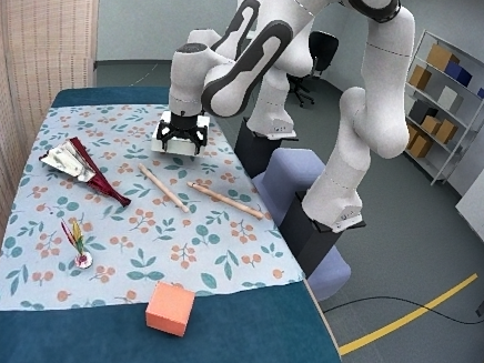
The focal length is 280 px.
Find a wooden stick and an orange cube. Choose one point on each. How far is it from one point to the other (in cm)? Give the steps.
Wooden stick: at (221, 198), depth ≈ 77.6 cm
Orange cube: at (170, 313), depth ≈ 46.2 cm
Offset in the image plane ≈ 23.5 cm
Depth offset = 77.6 − 46.2 = 31.4 cm
Straight-line distance = √(offset in the image plane² + depth offset²) = √(23.5² + 31.4²) = 39.2 cm
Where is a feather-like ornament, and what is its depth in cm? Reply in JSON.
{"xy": [82, 260], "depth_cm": 54.7}
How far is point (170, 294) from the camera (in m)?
0.487
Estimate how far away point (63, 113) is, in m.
0.973
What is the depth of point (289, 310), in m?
0.588
